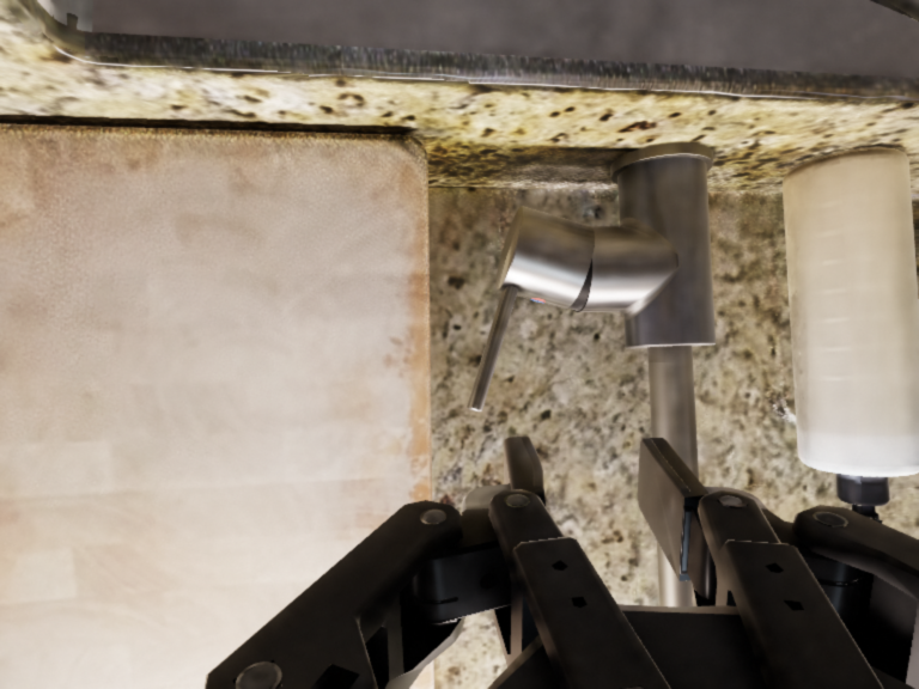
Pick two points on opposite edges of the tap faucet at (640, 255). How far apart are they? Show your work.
True size ≈ 10.4 cm
Opposite edges: (639, 149), (642, 347)
Size in the image = √((642 − 639)² + (347 − 149)²) = 198 px
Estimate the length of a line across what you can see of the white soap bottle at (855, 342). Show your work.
True size ≈ 17.4 cm
Opposite edges: (844, 150), (864, 475)
Size in the image = √((864 − 844)² + (475 − 150)²) = 326 px
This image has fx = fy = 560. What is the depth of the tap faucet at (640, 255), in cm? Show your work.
Distance from the camera = focal length × true size ÷ size in the image = 560 × 10.4 ÷ 198 = 29.4 cm
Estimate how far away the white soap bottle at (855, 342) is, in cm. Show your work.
Distance from the camera = focal length × true size ÷ size in the image = 560 × 17.4 ÷ 326 = 29.9 cm
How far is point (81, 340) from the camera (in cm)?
24.8
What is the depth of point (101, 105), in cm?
22.9
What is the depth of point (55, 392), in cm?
25.0
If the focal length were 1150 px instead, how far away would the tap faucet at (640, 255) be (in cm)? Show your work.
Distance from the camera = focal length × true size ÷ size in the image = 1150 × 10.4 ÷ 198 = 60.4 cm
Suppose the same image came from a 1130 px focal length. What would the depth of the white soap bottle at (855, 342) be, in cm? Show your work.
Distance from the camera = focal length × true size ÷ size in the image = 1130 × 17.4 ÷ 326 = 60.3 cm
